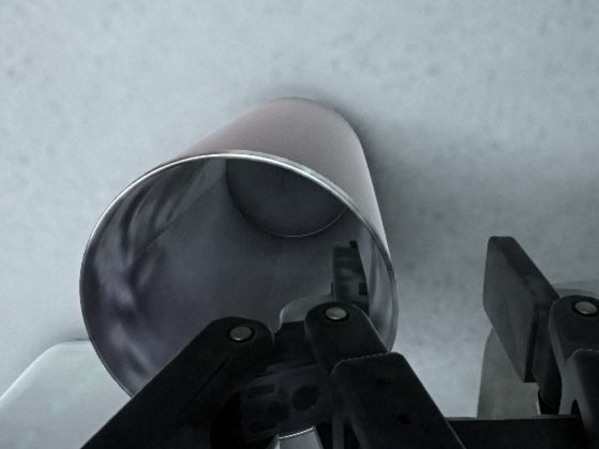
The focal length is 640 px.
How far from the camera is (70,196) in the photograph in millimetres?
325

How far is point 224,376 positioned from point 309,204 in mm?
200

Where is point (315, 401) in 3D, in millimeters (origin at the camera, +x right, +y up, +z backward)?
(3, -34, -123)

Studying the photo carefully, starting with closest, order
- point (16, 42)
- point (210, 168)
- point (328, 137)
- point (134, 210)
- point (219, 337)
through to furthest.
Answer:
point (219, 337), point (134, 210), point (328, 137), point (210, 168), point (16, 42)

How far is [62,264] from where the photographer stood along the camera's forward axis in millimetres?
339

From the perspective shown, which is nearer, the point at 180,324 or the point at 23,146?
the point at 180,324

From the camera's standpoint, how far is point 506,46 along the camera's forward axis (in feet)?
0.915

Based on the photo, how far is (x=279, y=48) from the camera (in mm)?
290

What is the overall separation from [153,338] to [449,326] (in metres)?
0.177

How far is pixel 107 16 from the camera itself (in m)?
0.293

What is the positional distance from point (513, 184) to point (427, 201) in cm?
4.2

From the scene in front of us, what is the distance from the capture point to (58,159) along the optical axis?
319 millimetres

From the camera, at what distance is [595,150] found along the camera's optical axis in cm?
29.0

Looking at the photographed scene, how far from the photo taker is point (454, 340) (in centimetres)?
33.2

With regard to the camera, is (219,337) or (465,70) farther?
(465,70)

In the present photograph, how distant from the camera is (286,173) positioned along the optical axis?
300mm

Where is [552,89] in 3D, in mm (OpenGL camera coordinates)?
(114, 61, -283)

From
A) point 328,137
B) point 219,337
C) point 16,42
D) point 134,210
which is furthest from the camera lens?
point 16,42

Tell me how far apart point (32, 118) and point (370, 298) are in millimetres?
201

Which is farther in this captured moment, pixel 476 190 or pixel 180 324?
pixel 476 190

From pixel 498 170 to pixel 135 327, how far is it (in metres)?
0.184

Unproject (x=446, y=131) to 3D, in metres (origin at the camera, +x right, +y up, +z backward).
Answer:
(0.068, 0.043, -0.294)

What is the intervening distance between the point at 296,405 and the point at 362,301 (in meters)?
0.026
